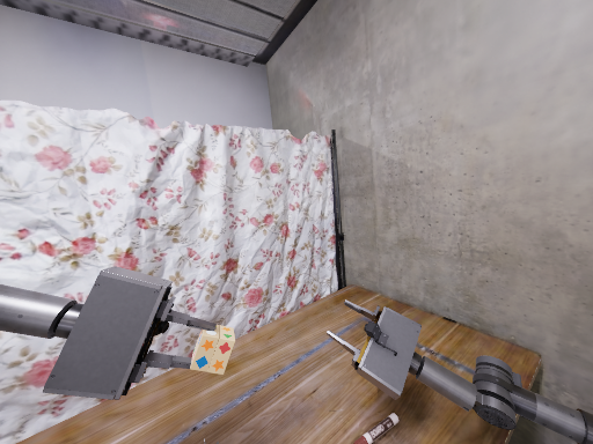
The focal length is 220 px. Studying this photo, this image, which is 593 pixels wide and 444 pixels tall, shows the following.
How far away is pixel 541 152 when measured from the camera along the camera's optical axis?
1.999ft

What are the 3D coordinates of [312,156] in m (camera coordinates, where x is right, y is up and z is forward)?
(0.078, 0.326, 1.103)

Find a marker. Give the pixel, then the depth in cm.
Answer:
(389,422), 51.0 cm

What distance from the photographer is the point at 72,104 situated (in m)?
1.16

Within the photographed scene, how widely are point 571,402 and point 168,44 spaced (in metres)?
2.40

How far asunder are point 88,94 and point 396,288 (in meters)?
1.90

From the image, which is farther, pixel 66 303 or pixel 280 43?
pixel 280 43

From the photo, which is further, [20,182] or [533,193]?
[533,193]

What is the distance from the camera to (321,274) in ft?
3.84

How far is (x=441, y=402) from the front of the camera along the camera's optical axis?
1.835 feet

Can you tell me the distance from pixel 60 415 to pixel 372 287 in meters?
1.22

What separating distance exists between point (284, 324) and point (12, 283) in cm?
81.1

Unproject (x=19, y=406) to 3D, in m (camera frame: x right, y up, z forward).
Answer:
(-0.704, -0.469, 0.562)

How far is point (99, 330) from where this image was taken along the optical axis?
286mm

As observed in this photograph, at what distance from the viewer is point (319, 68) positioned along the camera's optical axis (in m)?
1.25

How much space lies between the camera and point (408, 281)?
3.300 ft

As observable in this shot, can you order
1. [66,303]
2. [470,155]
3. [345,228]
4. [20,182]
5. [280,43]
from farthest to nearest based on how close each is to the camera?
1. [280,43]
2. [345,228]
3. [470,155]
4. [20,182]
5. [66,303]

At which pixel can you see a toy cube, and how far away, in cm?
(210, 356), 32.4 cm

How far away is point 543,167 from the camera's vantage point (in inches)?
24.02
